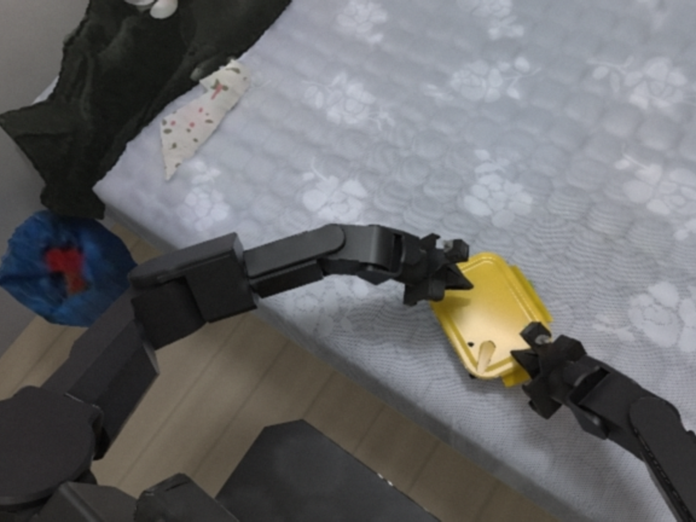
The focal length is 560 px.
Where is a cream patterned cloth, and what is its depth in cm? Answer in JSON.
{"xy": [224, 91], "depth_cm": 126.6}
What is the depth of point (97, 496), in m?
0.457
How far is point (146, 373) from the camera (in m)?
0.659
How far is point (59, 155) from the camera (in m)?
1.240
